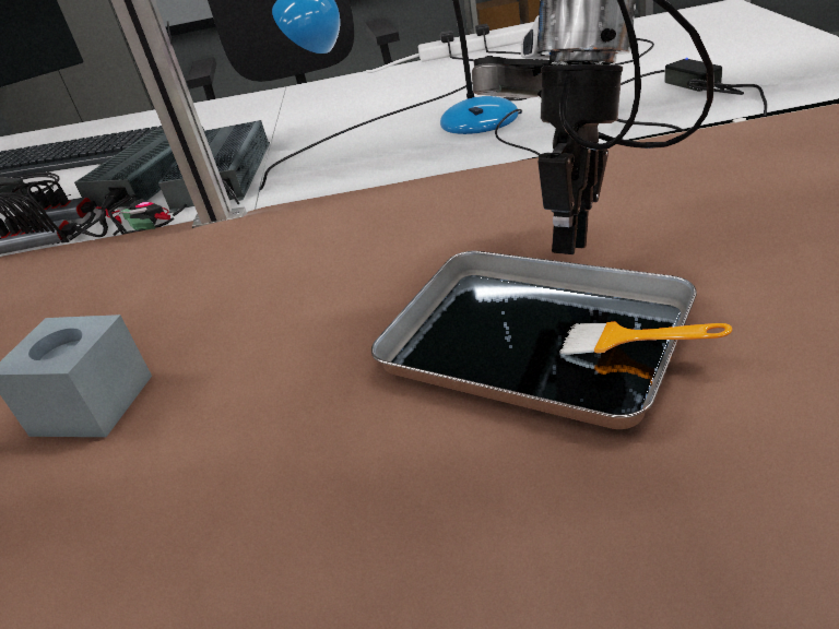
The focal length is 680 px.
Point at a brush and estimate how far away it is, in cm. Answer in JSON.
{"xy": [599, 340], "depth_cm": 61.8}
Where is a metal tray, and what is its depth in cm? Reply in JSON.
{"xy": [434, 340], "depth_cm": 68.4}
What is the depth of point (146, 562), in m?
0.519
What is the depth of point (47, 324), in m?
0.684
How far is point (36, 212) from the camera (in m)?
1.033
